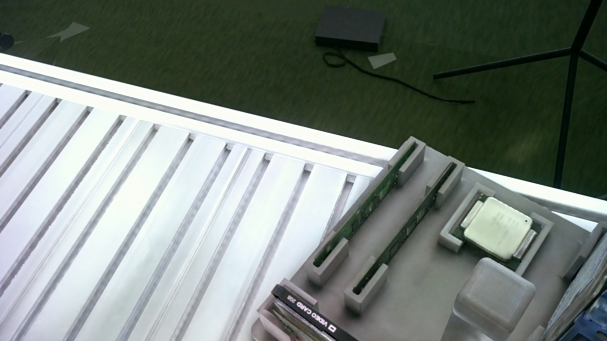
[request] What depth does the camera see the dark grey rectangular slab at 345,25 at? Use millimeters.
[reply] 1739 mm.
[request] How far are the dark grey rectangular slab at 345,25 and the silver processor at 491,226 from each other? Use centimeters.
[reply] 141.9 cm.
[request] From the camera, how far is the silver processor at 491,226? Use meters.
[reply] 0.414 m.
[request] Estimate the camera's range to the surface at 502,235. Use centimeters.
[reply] 40.9 cm.
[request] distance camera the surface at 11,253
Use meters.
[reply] 0.465 m.
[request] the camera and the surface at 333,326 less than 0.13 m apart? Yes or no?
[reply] No.
